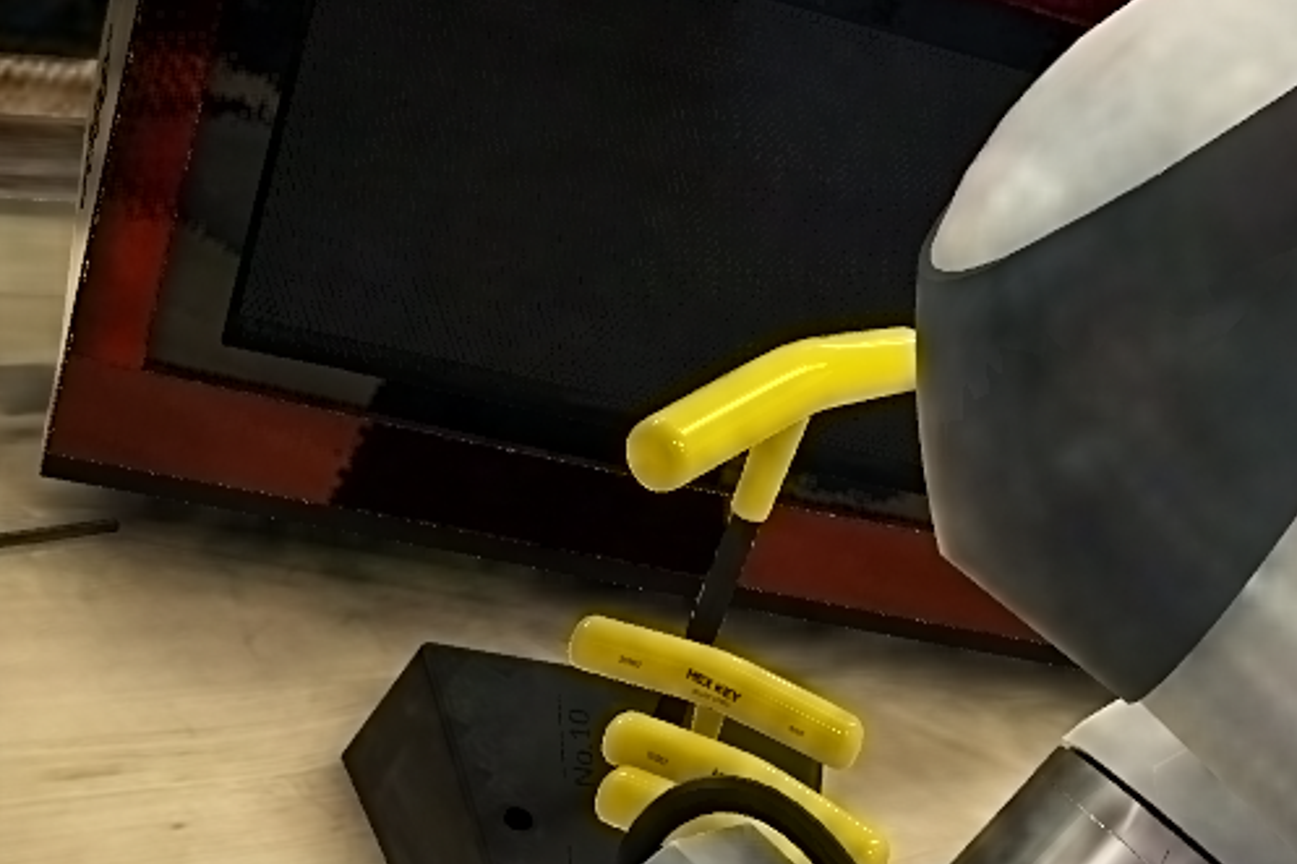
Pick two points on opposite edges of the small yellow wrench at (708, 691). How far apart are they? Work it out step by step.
Real span: about 7.8 cm
Opposite edges: (574, 633), (855, 754)
Span in pixels = sqrt((855 - 574)^2 + (754 - 633)^2) = 306 px
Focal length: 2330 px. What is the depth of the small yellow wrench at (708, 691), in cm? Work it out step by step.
Depth = focal length * real span / span in pixels = 2330 * 7.8 / 306 = 59.4 cm
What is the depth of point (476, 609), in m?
0.809
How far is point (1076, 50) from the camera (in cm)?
27.2
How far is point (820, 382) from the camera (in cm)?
60.4
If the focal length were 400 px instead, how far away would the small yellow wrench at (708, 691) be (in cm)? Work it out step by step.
Depth = focal length * real span / span in pixels = 400 * 7.8 / 306 = 10.2 cm
